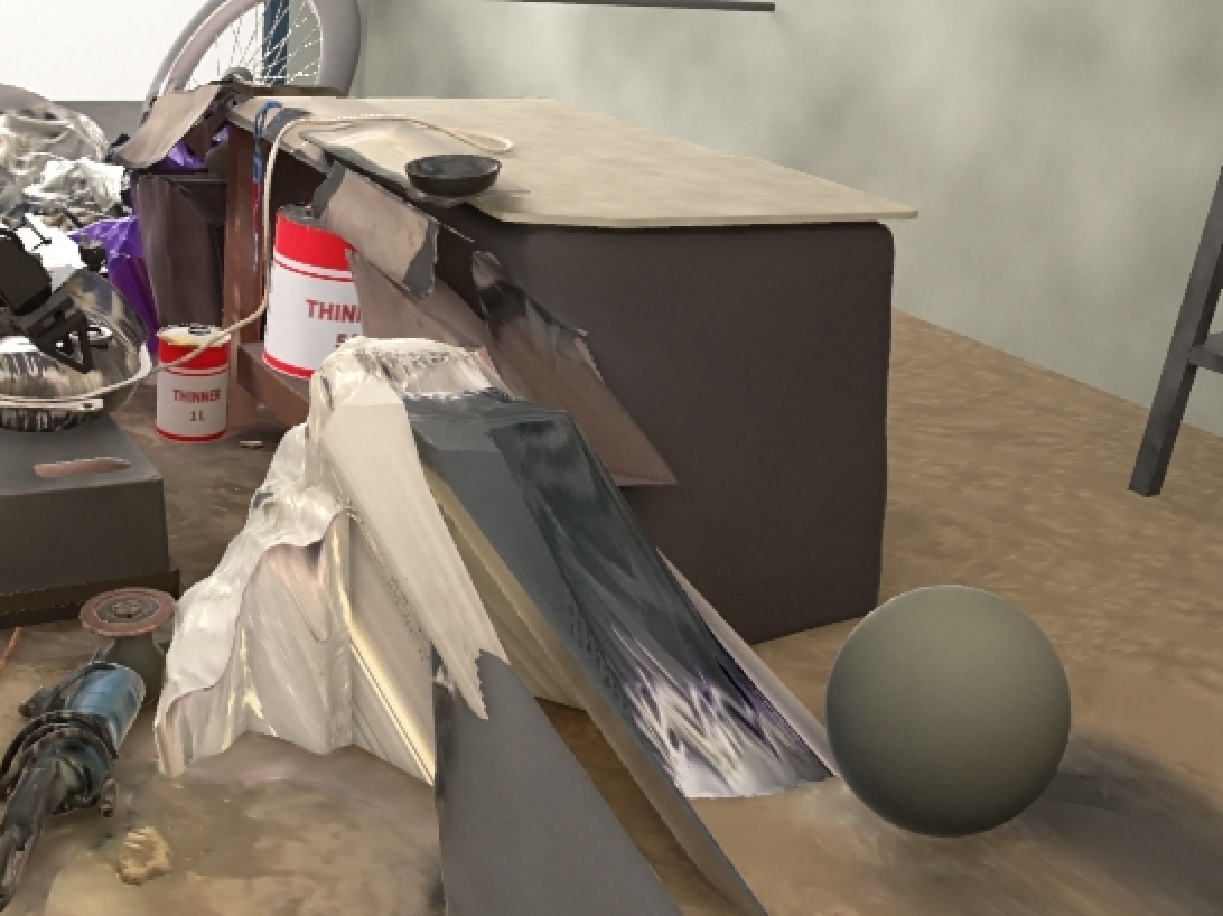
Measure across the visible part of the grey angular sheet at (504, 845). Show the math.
True span: about 17.6 cm
Endpoints: (443, 888), (593, 785)
Span in the image = sqrt((593 - 443)^2 + (888 - 785)^2) = 182 px
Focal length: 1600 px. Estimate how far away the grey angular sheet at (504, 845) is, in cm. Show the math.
Depth = focal length * true span / span in the image = 1600 * 17.6 / 182 = 154.7 cm
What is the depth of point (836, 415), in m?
2.15
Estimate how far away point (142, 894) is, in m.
1.54
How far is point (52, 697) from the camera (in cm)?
170.7
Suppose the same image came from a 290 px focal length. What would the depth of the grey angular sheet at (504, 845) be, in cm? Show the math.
Depth = focal length * true span / span in the image = 290 * 17.6 / 182 = 28.0 cm
